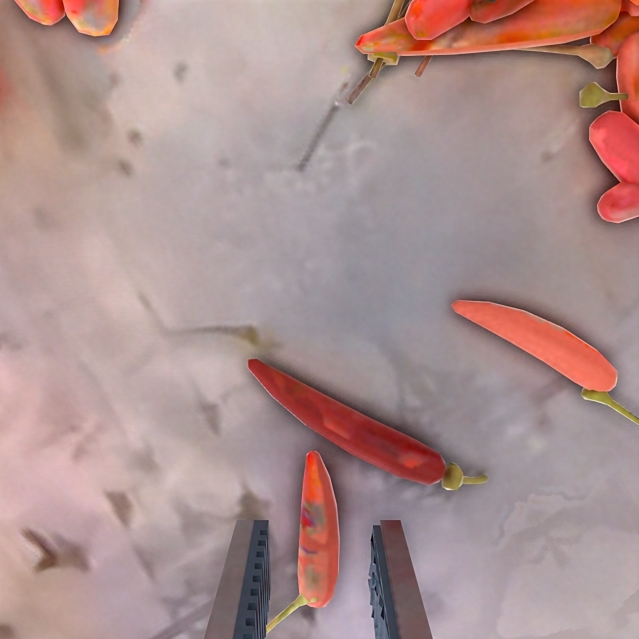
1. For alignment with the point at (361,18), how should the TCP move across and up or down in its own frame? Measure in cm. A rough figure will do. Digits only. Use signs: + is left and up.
[-1, +14]
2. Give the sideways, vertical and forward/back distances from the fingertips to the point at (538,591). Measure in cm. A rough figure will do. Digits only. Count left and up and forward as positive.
[-7, -3, +2]
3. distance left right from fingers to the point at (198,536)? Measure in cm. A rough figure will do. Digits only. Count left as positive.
+4
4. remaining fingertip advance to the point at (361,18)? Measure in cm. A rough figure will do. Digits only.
3
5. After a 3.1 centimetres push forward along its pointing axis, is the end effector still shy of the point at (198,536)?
no
